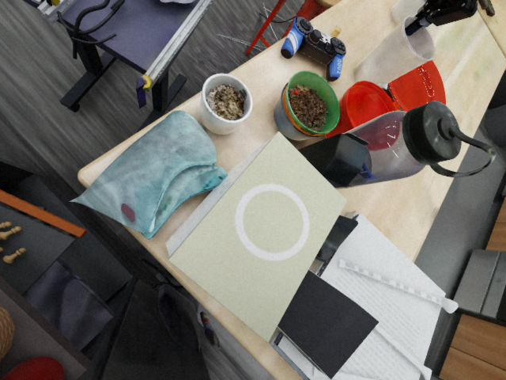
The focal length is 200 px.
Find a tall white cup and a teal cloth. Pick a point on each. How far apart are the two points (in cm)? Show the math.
Tall white cup: pixel (383, 65), depth ≈ 44.2 cm
Teal cloth: pixel (172, 146), depth ≈ 29.7 cm
Difference across the image ≈ 46.6 cm
Depth difference = 44.2 - 29.7 = 14.5 cm
Total distance = √(difference across the image² + depth difference²) = √(46.6² + 14.5²) = 48.8 cm
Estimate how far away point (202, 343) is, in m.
1.241
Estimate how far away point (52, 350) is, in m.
0.406
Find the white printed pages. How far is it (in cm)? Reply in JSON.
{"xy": [404, 309], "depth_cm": 35.4}
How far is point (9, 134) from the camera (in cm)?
107.4
